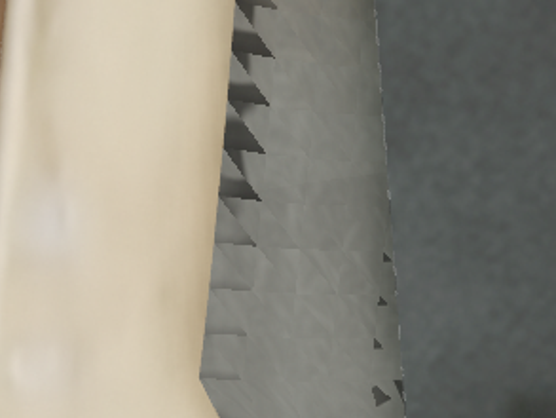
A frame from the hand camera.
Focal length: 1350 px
The z-distance from the camera to the point at (x=547, y=228) is 19.5 cm.
From the viewpoint of this photo, the point at (x=230, y=162) is 19.8 cm away.
The point at (x=14, y=179) and the point at (x=143, y=80) are 2.5 cm apart.
The actual distance between the point at (x=329, y=405) and the point at (x=448, y=371) is close to 1.9 cm.
Measured from the camera, the point at (x=14, y=179) is 20.8 cm away.
